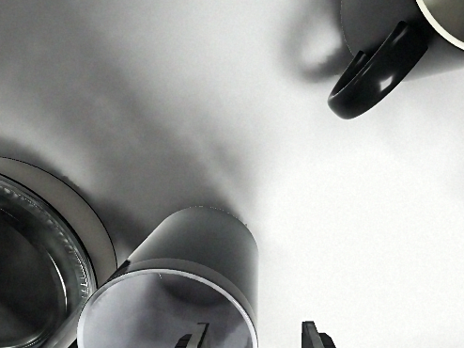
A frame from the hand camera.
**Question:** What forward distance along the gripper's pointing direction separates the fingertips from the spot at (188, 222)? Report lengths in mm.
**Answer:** About 41 millimeters along the axis.

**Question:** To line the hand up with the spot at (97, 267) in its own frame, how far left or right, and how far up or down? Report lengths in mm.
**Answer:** Aligning the claw with the spot at (97, 267) in the tool frame takes 111 millimeters to the left and 23 millimeters up.

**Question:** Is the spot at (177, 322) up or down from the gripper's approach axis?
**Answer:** In the gripper frame, the vertical direction toward the spot at (177, 322) is down.

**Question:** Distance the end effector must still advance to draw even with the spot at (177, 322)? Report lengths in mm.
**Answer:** Close to 64 millimeters.

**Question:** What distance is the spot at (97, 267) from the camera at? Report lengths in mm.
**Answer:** I'd say 209 millimeters.

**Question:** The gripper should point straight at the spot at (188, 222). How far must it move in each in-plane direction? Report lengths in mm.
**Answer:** Move 44 millimeters to the left and 56 millimeters up to align with the spot at (188, 222).

